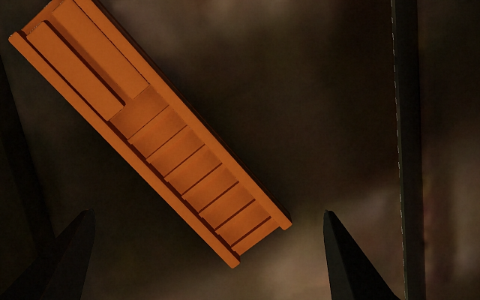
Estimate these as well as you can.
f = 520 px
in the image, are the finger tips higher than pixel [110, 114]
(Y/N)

N

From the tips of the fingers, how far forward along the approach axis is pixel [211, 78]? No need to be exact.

2 centimetres

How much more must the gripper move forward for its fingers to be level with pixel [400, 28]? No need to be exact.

3 centimetres

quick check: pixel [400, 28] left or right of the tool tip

Right

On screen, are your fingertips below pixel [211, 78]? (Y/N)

Y

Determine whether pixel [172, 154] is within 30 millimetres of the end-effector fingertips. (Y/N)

Y

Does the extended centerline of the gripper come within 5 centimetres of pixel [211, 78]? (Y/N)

Y

